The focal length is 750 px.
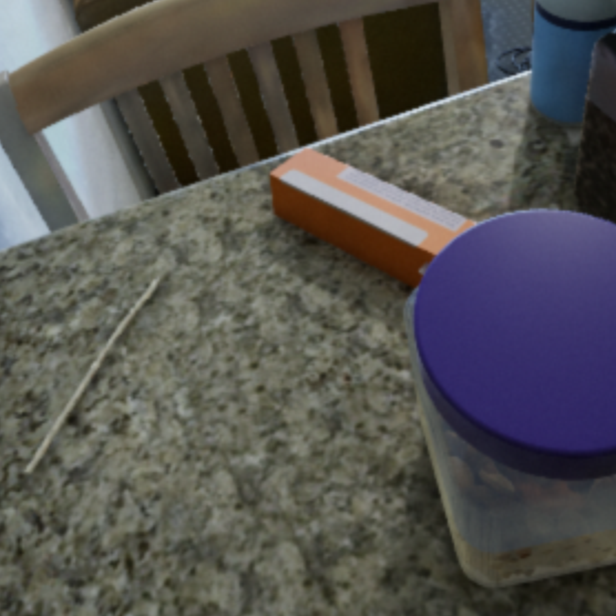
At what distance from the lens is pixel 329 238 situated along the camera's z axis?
21.77 inches

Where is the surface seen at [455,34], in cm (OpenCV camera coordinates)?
(14.1, -26.1, 68.3)

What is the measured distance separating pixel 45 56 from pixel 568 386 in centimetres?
53.9

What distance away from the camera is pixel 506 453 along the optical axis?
298mm

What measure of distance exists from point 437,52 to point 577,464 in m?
1.502

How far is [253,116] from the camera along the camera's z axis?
64.43 inches

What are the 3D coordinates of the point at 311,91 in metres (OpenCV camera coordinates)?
(0.004, -0.221, 0.737)

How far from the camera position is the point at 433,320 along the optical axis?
31.9 cm

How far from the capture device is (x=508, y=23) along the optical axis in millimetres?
2061

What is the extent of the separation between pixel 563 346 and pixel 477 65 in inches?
19.19

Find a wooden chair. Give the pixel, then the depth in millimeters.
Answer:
(105, 63), 652 millimeters

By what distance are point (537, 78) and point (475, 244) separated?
285 millimetres

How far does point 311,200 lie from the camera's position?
53.7 centimetres

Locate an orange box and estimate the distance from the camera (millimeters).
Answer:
[371, 209], 519 millimeters

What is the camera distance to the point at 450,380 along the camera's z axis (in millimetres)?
304

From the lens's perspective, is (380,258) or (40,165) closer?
(380,258)

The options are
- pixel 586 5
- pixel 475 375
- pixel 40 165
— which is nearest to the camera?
pixel 475 375

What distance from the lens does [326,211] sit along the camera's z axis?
53.3 centimetres
